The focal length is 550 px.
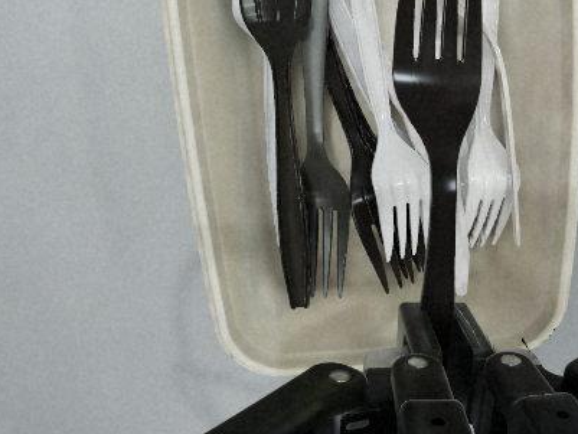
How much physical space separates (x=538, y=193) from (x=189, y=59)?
0.149 meters

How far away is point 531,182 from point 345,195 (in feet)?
0.272

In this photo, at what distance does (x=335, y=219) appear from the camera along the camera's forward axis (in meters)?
0.257

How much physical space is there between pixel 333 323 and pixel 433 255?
105mm

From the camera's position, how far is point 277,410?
10.3 cm

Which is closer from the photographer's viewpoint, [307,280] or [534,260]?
[534,260]

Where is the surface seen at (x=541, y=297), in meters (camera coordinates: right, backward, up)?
(0.110, -0.223, -0.036)

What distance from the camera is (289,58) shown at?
0.215 meters

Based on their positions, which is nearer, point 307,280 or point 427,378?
point 427,378

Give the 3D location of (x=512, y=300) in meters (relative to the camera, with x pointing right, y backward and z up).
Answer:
(0.102, -0.236, -0.038)

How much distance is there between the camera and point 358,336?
240mm

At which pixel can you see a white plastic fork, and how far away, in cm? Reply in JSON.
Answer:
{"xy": [410, 183], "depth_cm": 21.6}

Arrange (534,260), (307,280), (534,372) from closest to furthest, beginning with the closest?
(534,372)
(534,260)
(307,280)

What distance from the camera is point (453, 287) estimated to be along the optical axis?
153mm

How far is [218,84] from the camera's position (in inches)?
8.25

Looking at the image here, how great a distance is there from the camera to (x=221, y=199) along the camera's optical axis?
0.218 meters

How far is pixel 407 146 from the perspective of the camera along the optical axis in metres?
0.223

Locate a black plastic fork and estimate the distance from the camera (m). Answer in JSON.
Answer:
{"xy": [443, 124], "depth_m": 0.154}

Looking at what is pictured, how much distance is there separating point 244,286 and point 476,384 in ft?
0.426
